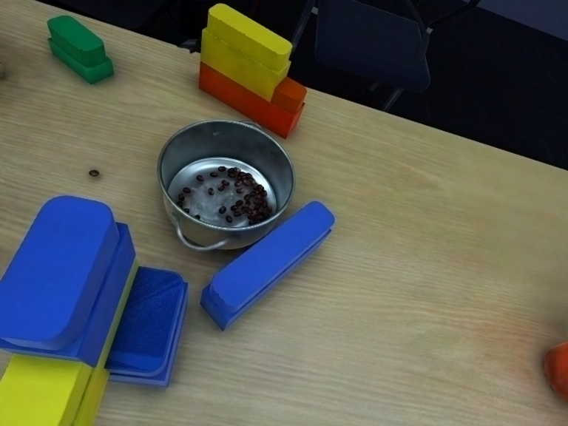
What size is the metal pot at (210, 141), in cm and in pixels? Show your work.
Actual size: about 12.2 cm
Opposite edges: (163, 199), (292, 166)
Apparent size = sqrt((292 - 163)^2 + (199 - 166)^2) = 133 px
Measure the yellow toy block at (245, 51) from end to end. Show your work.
Actual size: about 9.7 cm
Opposite edges: (205, 28), (286, 76)
Apparent size = sqrt((286 - 205)^2 + (76 - 28)^2) = 94 px
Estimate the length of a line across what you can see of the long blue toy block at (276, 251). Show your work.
Actual size: about 13.3 cm
Opposite edges: (207, 313), (326, 208)
Apparent size = sqrt((326 - 207)^2 + (313 - 208)^2) = 159 px
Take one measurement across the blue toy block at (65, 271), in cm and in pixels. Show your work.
Actual size: about 6.6 cm
Opposite edges: (36, 356), (91, 200)
Apparent size = sqrt((91 - 36)^2 + (356 - 200)^2) = 165 px
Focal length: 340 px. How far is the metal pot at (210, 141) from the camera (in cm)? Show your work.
Distance = focal length * actual size / apparent size = 340 * 12.2 / 133 = 31.2 cm
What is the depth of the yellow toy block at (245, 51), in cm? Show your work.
Distance = focal length * actual size / apparent size = 340 * 9.7 / 94 = 35.1 cm
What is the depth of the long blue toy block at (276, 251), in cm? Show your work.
Distance = focal length * actual size / apparent size = 340 * 13.3 / 159 = 28.4 cm
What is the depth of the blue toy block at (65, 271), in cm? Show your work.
Distance = focal length * actual size / apparent size = 340 * 6.6 / 165 = 13.6 cm
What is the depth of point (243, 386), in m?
0.267
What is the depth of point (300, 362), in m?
0.288
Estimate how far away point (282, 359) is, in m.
0.285
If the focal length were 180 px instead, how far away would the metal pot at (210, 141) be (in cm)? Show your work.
Distance = focal length * actual size / apparent size = 180 * 12.2 / 133 = 16.5 cm
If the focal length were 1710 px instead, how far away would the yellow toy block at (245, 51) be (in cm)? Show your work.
Distance = focal length * actual size / apparent size = 1710 * 9.7 / 94 = 176.5 cm
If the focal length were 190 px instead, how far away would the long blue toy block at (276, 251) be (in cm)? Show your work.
Distance = focal length * actual size / apparent size = 190 * 13.3 / 159 = 15.9 cm
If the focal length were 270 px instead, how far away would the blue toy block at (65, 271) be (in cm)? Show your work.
Distance = focal length * actual size / apparent size = 270 * 6.6 / 165 = 10.8 cm
